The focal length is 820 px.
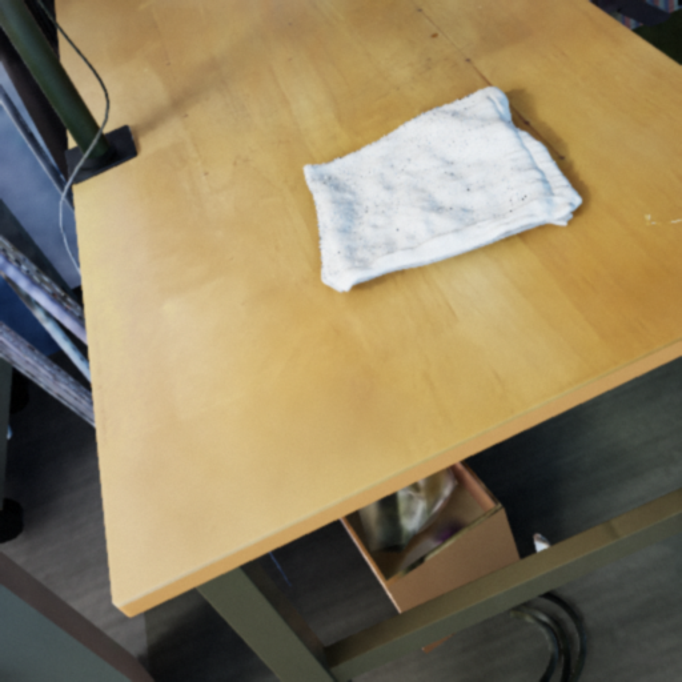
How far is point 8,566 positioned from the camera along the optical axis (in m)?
1.158

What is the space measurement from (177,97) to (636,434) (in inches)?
39.39

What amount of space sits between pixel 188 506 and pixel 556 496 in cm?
101.7

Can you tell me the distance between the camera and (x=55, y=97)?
90.2 centimetres

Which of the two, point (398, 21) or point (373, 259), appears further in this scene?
point (398, 21)

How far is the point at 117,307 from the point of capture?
2.526 feet

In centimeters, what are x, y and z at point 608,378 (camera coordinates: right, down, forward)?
(18.2, 2.6, 55.9)

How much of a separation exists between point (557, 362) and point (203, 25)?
79.8 cm

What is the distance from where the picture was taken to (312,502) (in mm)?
557

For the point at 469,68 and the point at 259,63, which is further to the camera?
the point at 259,63

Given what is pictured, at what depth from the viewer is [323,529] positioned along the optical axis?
61.68 inches

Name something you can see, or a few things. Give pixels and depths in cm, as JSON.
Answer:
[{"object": "speckled towel", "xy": [445, 159], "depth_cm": 73.8}]

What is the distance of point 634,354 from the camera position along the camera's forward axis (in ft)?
1.823

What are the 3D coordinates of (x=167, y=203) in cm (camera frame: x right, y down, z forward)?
(-18.3, -14.5, 86.3)

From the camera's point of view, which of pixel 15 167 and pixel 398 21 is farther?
pixel 15 167

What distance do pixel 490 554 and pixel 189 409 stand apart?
0.753 metres

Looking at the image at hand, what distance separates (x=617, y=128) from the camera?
71.7 centimetres

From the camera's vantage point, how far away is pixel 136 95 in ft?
3.462
